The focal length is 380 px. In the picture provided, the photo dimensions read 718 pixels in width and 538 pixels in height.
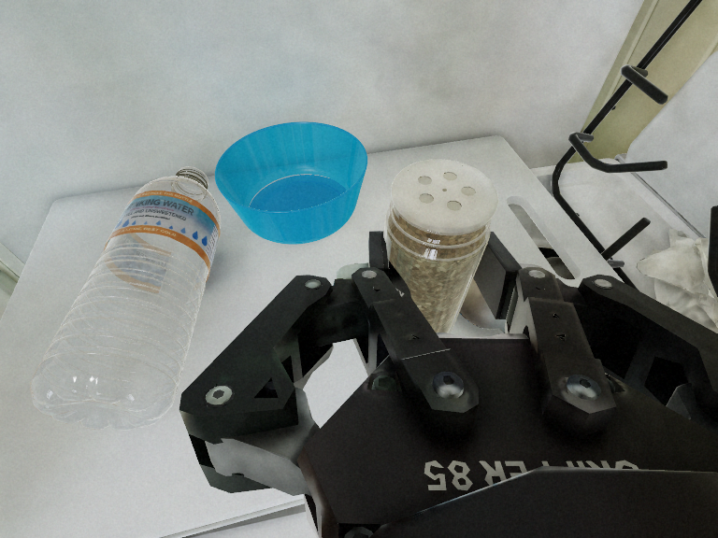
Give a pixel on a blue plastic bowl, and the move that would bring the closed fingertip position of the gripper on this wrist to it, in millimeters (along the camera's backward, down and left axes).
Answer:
(330, 197), offset (-169, -56, 57)

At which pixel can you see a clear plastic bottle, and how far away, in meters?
(158, 289), 0.213 meters

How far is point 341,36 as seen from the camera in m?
0.299

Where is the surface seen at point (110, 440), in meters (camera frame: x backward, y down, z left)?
(-0.213, 0.097, 0.141)

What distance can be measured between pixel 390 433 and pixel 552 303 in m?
0.060

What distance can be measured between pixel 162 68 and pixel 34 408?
250 mm

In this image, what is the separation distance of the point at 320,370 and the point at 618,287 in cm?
17.0

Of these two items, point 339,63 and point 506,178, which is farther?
point 506,178

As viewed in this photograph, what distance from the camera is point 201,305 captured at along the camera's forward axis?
270 millimetres

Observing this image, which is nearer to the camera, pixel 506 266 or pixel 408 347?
pixel 408 347

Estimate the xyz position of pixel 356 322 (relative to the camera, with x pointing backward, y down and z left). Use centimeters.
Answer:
(-12.4, 1.8, 0.1)

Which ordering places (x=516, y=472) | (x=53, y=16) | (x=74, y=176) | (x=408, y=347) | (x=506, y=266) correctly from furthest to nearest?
1. (x=74, y=176)
2. (x=53, y=16)
3. (x=506, y=266)
4. (x=408, y=347)
5. (x=516, y=472)

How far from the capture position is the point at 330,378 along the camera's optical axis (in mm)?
234

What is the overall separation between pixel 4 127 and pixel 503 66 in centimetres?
42.3

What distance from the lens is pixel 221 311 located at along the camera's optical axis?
267 millimetres

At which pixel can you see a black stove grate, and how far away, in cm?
(634, 72), 27.6 cm

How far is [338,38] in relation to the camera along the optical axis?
0.983ft

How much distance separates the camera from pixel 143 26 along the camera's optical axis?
0.266 metres

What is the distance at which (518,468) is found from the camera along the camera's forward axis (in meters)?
0.068

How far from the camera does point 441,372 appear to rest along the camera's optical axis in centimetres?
7.7
